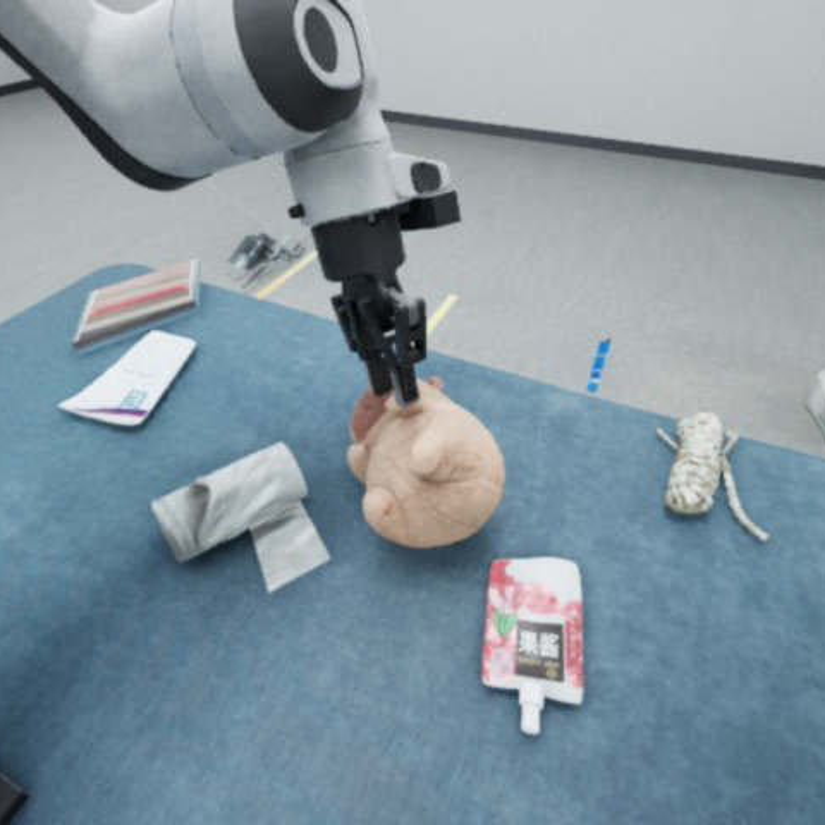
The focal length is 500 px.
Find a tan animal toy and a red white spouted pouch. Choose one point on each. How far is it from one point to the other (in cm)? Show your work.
Tan animal toy: pixel (421, 470), depth ≈ 41.7 cm
Red white spouted pouch: pixel (531, 602), depth ≈ 46.1 cm
Difference in the image plane ≈ 16.3 cm
Depth difference = 46.1 - 41.7 = 4.4 cm
Distance = sqrt(difference in the image plane^2 + depth difference^2) = sqrt(16.3^2 + 4.4^2) = 16.9 cm
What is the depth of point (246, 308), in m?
0.846
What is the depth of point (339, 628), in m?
0.462
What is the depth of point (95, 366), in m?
0.732
